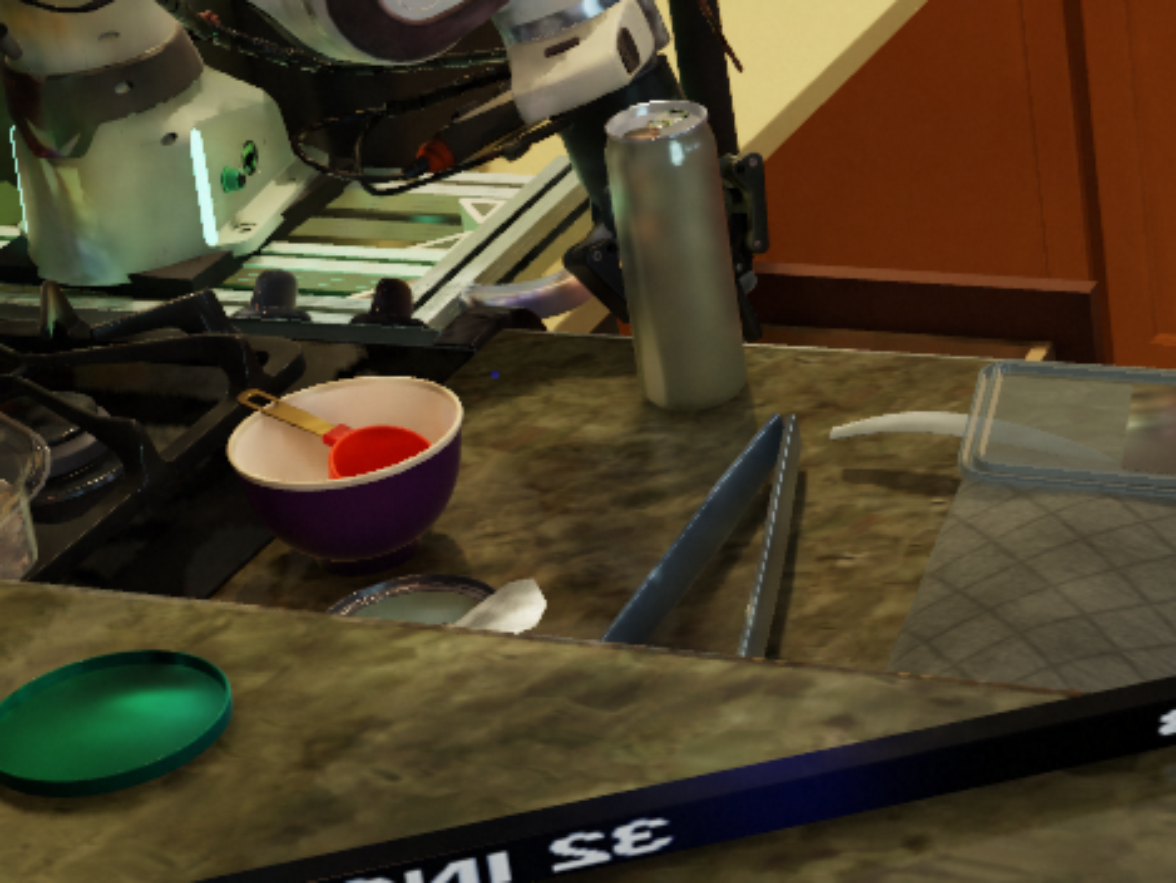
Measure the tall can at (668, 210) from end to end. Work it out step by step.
Actual span ≈ 16.0 cm
Edges: (653, 103), (698, 408)
Apparent span = sqrt((698 - 653)^2 + (408 - 103)^2) = 308 px
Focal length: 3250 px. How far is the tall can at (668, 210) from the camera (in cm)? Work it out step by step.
Depth = focal length * actual span / apparent span = 3250 * 16.0 / 308 = 168.8 cm
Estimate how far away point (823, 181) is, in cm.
352.9
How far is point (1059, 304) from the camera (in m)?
1.93
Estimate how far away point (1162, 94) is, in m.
3.34
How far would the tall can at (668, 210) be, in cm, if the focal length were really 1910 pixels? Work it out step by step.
Depth = focal length * actual span / apparent span = 1910 * 16.0 / 308 = 99.2 cm
